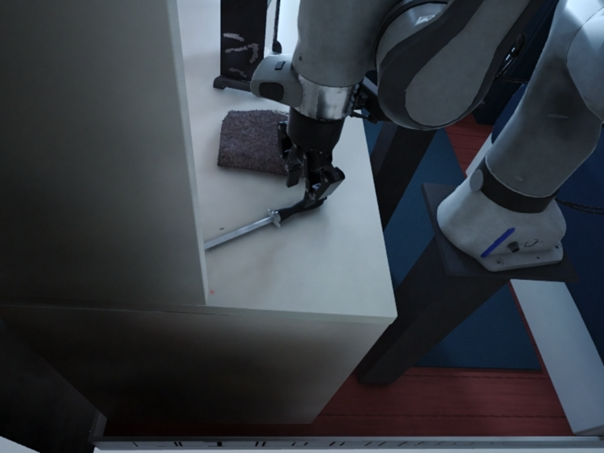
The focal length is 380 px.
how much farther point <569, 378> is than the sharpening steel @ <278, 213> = 65.2 centimeters
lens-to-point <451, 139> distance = 218.4 centimeters
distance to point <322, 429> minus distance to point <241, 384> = 32.6 centimeters
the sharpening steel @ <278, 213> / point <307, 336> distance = 20.6 centimeters
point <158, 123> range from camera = 29.4 centimeters
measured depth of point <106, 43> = 24.5 centimeters
